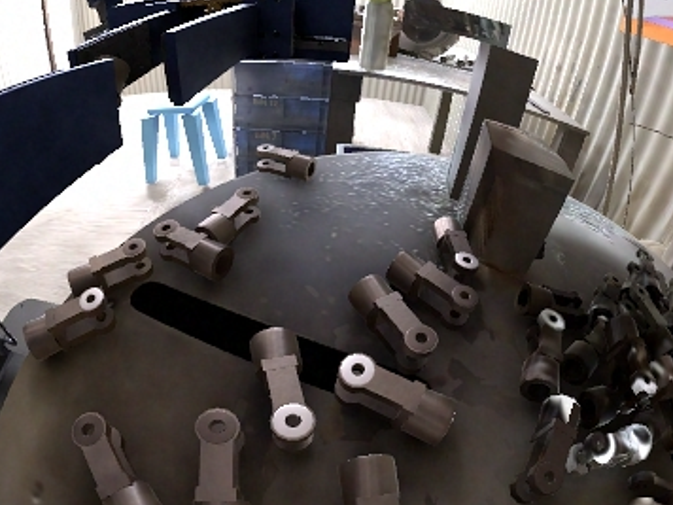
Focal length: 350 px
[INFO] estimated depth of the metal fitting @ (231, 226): 5.1 inches.
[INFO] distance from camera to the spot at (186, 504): 2.5 inches.
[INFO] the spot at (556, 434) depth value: 2.9 inches.
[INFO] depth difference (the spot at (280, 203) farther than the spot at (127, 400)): 3.2 inches.
